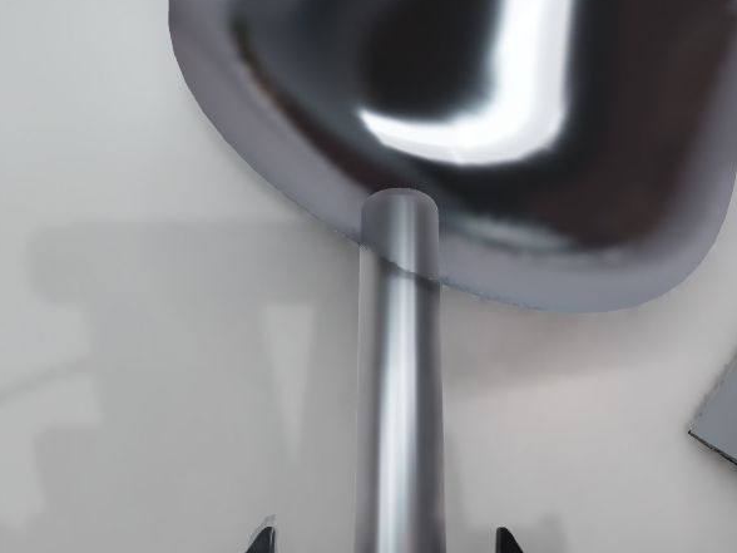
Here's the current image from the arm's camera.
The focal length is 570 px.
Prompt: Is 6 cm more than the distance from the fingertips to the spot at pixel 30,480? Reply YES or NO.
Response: NO

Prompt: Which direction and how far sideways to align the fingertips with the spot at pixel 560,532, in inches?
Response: right 1.9 in

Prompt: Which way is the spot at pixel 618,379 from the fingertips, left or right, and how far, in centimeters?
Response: right 6.6 cm

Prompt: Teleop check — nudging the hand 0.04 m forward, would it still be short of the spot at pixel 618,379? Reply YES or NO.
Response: YES

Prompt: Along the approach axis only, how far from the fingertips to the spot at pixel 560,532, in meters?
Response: 0.036 m

